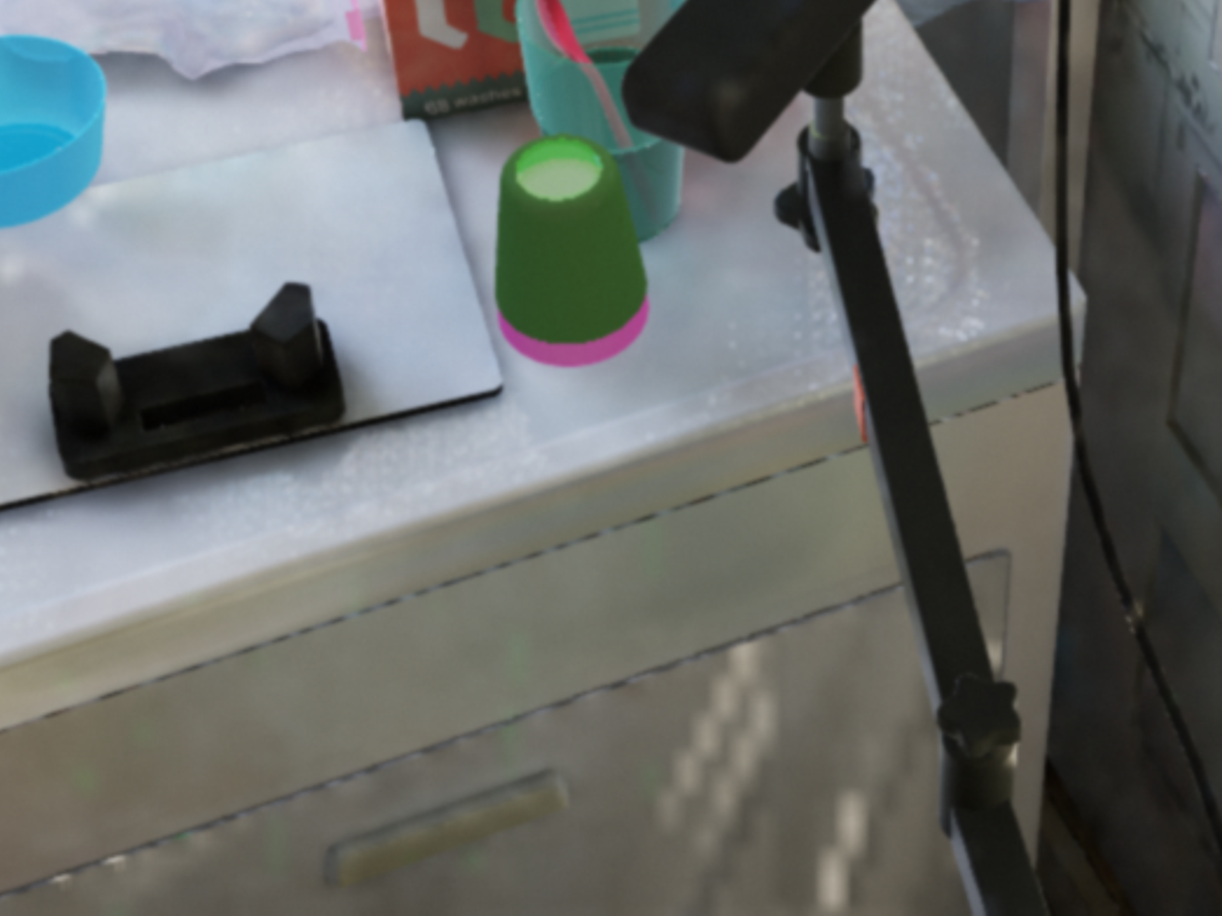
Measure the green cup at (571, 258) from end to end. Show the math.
Real size ≈ 10.4 cm
Edges: (571, 135), (571, 343)
Apparent size = 343 - 135 = 208 px
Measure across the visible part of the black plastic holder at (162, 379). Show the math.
Real size ≈ 13.7 cm
Edges: (51, 410), (334, 348)
Apparent size = √((334 - 51)² + (410 - 348)²) = 290 px
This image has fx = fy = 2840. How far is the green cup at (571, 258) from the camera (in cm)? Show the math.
Distance = focal length · real size / apparent size = 2840 · 10.4 / 208 = 142.0 cm
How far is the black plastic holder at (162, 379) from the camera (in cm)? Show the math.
Distance = focal length · real size / apparent size = 2840 · 13.7 / 290 = 134.2 cm
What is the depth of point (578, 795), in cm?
155.5
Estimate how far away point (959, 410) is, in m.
1.457
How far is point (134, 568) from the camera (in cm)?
133.4
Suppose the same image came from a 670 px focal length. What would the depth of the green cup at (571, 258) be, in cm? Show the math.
Distance = focal length · real size / apparent size = 670 · 10.4 / 208 = 33.5 cm
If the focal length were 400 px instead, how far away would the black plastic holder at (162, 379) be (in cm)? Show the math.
Distance = focal length · real size / apparent size = 400 · 13.7 / 290 = 18.9 cm
